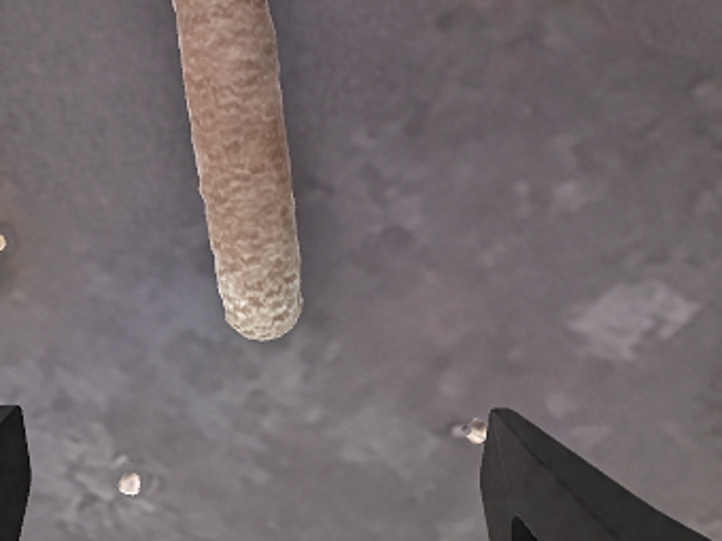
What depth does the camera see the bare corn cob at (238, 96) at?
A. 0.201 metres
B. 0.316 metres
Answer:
A. 0.201 metres
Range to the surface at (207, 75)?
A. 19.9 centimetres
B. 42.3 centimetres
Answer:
A. 19.9 centimetres
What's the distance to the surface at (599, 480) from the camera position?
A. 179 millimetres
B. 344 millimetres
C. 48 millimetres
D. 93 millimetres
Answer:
D. 93 millimetres
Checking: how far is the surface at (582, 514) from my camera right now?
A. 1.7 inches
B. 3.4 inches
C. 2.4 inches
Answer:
B. 3.4 inches
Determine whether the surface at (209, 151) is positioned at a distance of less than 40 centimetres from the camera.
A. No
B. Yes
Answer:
B. Yes
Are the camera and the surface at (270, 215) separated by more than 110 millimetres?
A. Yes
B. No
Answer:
A. Yes
